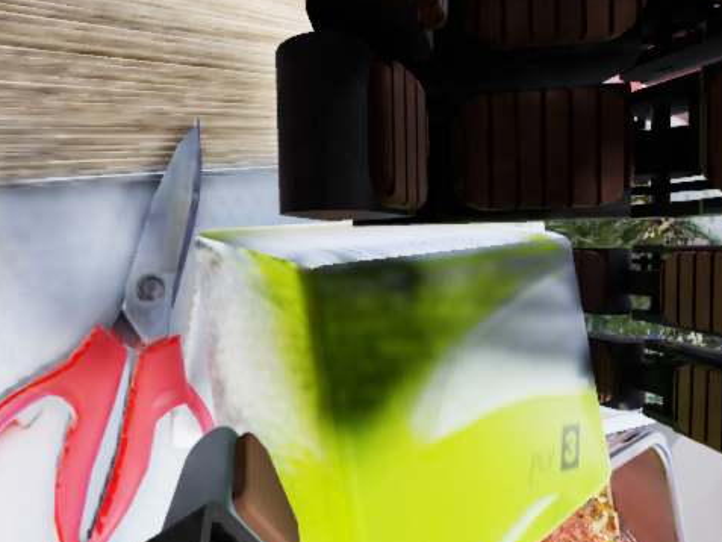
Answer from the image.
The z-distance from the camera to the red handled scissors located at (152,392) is 16.3 centimetres.
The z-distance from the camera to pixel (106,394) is 15.2 centimetres.
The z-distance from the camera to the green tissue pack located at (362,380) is 7.5 centimetres.
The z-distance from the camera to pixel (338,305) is 7.3 centimetres.
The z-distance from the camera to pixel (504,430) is 10.0 centimetres.
